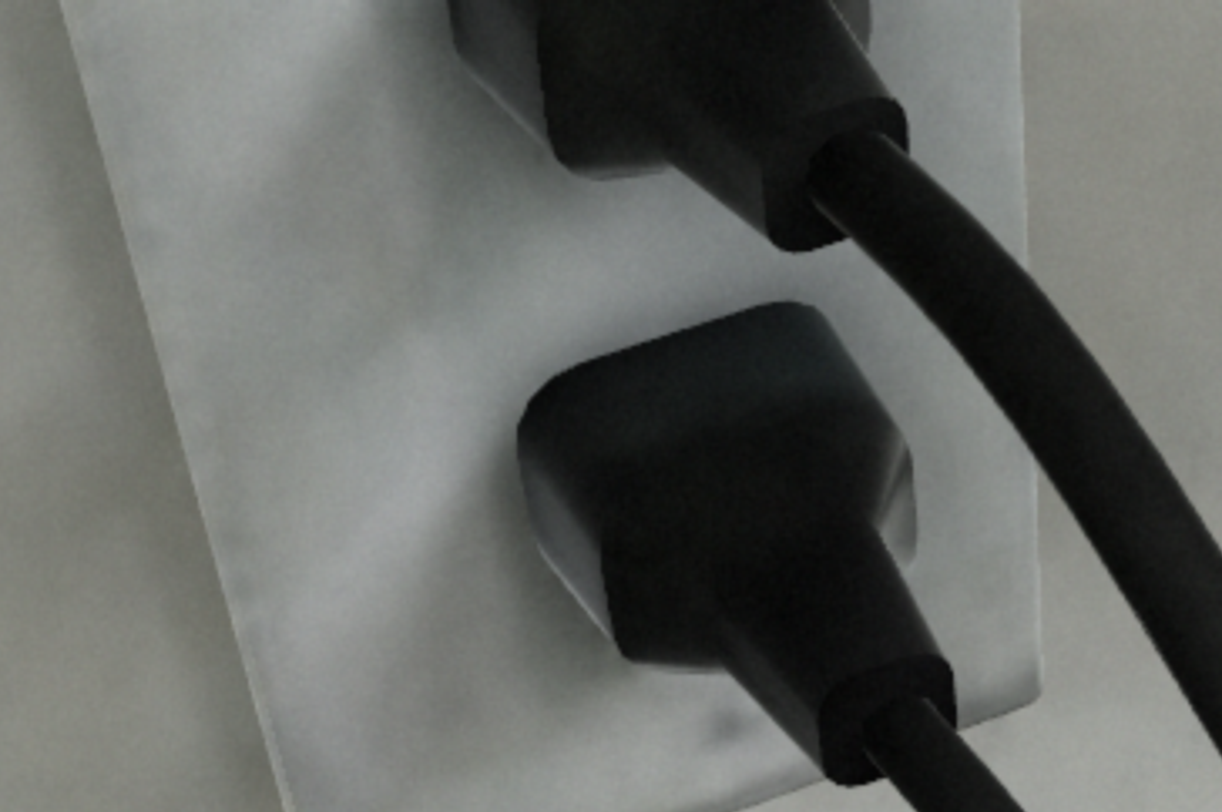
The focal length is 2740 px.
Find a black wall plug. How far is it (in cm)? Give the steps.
Pixel: (757, 491)
Endpoints: (593, 617), (915, 509)
Apparent size = √((915 − 593)² + (617 − 509)²) = 340 px
True size ≈ 2.6 cm
Depth = focal length × true size / apparent size = 2740 × 2.6 / 340 = 21.0 cm
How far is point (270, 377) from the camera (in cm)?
20.6
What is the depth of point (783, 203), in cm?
16.6
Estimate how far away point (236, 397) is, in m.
0.206
